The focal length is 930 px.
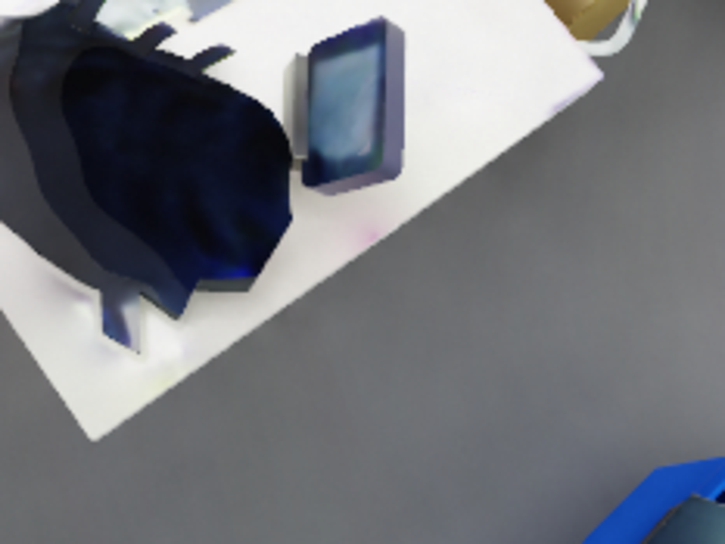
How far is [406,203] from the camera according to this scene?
1322 millimetres

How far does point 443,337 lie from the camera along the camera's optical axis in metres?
2.365

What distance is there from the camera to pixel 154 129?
3.785ft

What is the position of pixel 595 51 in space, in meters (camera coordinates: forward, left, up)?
(1.713, -0.405, 0.396)

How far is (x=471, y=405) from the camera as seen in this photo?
92.21 inches

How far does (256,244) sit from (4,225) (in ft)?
1.077

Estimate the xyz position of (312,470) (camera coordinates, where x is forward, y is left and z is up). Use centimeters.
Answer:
(218.3, 12.5, -45.8)

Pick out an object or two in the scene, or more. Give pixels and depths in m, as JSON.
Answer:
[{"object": "control panel", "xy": [334, 141], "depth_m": 1.213}]

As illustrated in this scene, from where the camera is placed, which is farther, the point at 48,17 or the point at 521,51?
the point at 521,51

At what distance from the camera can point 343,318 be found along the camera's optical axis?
229.9 cm

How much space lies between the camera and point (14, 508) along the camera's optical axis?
1.961 meters

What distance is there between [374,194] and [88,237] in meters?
0.406

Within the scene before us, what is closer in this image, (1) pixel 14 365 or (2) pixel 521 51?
(2) pixel 521 51

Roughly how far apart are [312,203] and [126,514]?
1082 mm

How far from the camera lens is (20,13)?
1214mm

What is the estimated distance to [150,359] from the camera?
116.0 centimetres

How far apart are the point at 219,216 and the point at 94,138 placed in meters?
0.190
